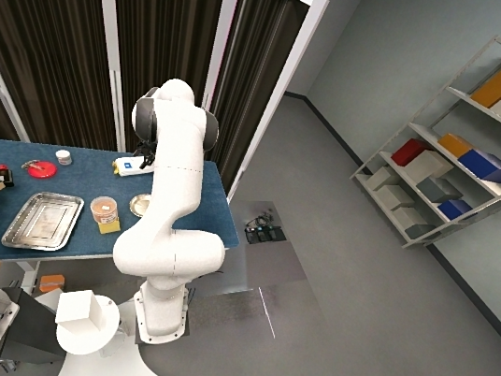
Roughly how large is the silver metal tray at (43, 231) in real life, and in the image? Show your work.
Actual size ≈ 19.9 cm
Edge pixels: (19, 211), (69, 233)
Apparent size = sqrt((69 - 19)^2 + (233 - 211)^2) = 55 px
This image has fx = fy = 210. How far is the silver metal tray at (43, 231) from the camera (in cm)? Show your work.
Depth = focal length * actual size / apparent size = 210 * 19.9 / 55 = 76.0 cm
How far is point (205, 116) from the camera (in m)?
0.536
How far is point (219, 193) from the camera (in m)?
1.163
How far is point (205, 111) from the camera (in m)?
0.548
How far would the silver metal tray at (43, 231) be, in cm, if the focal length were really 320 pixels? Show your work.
Depth = focal length * actual size / apparent size = 320 * 19.9 / 55 = 115.8 cm
